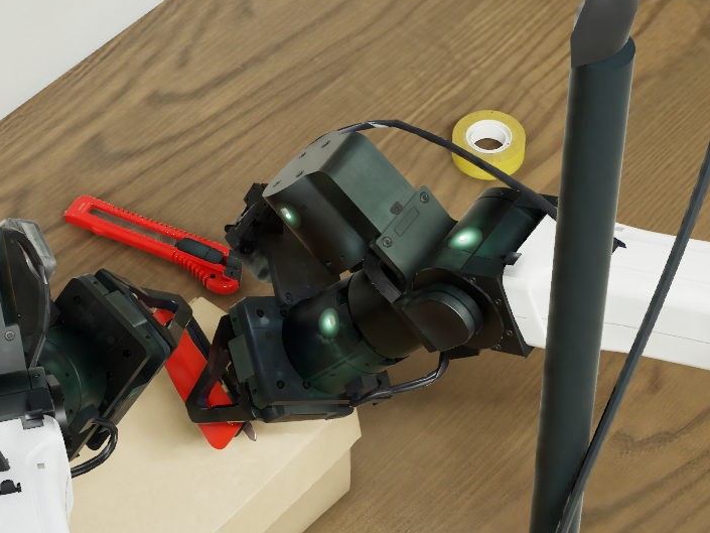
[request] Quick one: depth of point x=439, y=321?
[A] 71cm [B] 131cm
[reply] B
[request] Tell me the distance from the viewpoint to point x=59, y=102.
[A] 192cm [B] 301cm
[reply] A
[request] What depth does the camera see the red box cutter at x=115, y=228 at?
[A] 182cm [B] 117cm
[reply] A
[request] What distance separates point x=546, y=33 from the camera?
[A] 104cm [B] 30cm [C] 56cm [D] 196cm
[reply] D
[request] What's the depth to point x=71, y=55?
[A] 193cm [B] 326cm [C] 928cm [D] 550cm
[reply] A
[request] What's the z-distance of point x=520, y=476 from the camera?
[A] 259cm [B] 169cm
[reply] B
